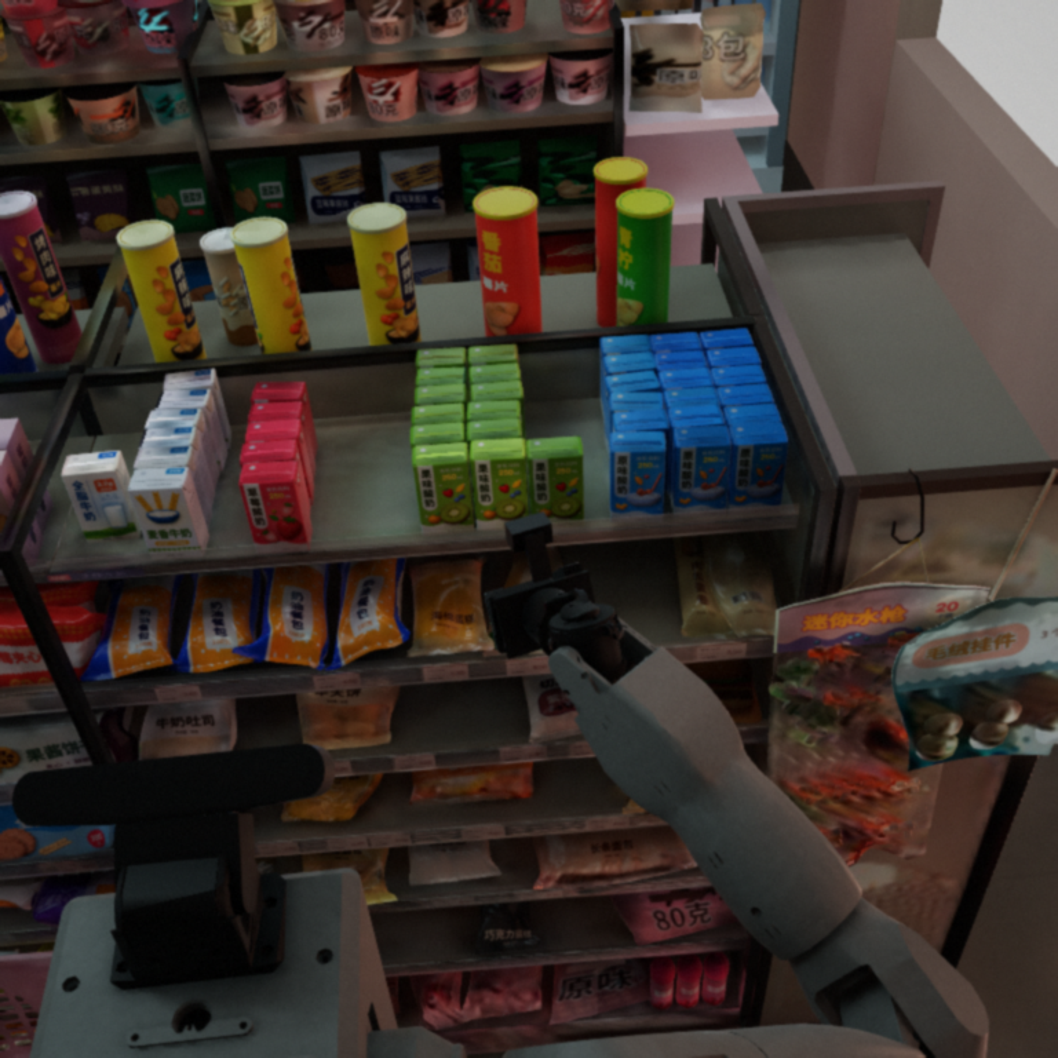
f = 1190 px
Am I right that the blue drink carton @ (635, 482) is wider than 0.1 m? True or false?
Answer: false
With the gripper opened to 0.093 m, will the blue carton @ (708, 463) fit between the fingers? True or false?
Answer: true
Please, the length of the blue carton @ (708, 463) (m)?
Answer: 0.10 m
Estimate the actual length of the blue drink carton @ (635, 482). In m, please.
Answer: 0.10 m
